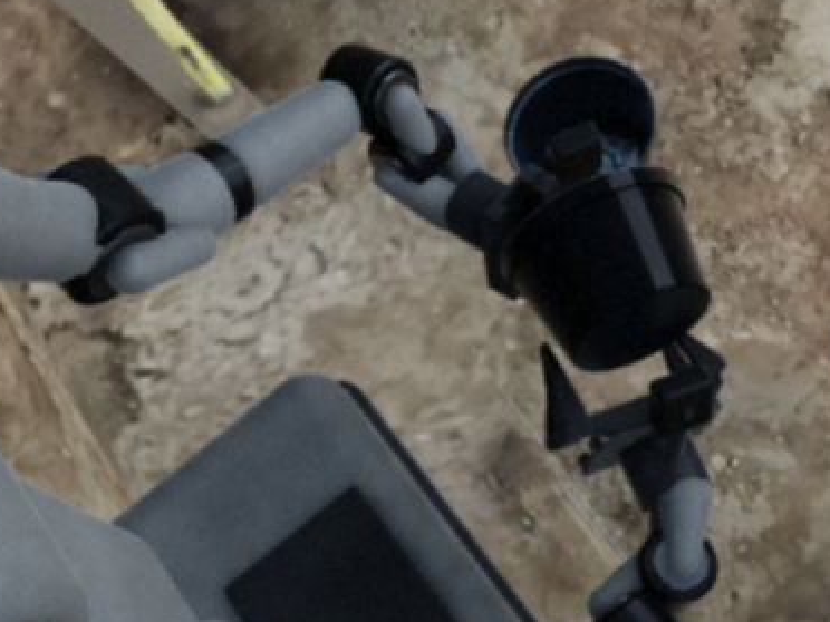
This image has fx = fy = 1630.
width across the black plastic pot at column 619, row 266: 4.9 inches
